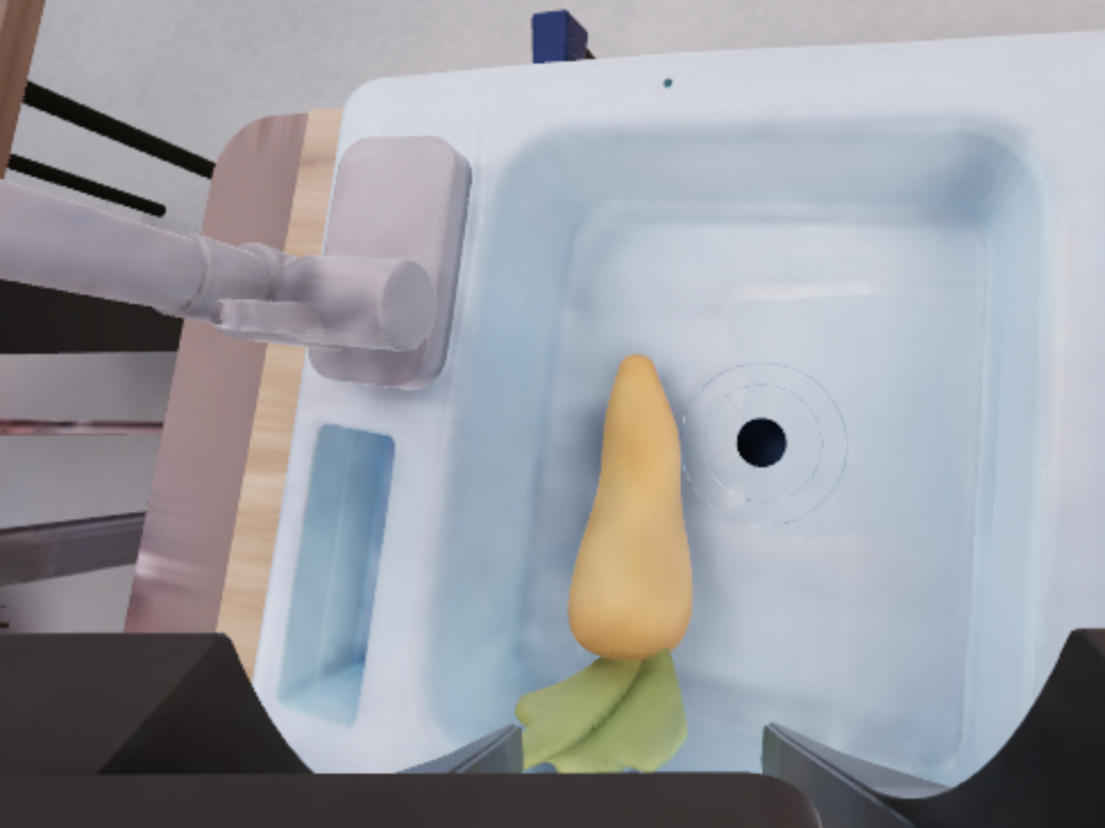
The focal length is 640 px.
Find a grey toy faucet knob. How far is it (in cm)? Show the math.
Position in the image: (323, 286)
Endpoints: (319, 342), (327, 256)
Size in pixels = √((327 − 319)² + (342 − 256)²) = 86 px
True size ≈ 2.3 cm
Distance from the camera = focal length × true size / size in pixels = 640 × 2.3 / 86 = 17.1 cm
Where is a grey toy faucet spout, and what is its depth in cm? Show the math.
Position in the image: (82, 262)
Endpoints: (72, 292), (96, 208)
Size in pixels = √((96 − 72)² + (292 − 208)²) = 87 px
True size ≈ 1.9 cm
Distance from the camera = focal length × true size / size in pixels = 640 × 1.9 / 87 = 14.0 cm
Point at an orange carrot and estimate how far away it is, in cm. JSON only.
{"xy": [647, 713], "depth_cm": 18.9}
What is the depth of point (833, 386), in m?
0.234
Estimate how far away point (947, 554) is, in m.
0.216
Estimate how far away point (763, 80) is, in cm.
20.1
